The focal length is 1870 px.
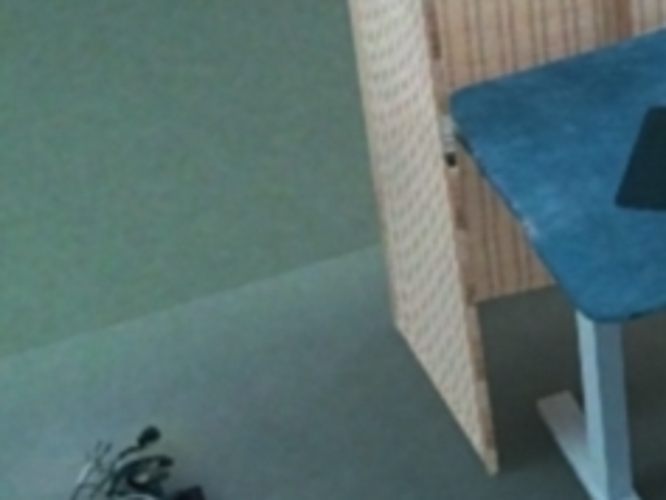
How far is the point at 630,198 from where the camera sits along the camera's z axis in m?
2.944

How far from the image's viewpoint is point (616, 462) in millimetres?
3356

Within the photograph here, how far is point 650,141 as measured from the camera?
3.062 meters

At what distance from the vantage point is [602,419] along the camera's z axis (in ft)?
10.789

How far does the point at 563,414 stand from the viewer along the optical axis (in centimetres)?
362.7

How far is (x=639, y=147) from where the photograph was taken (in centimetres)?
305.3
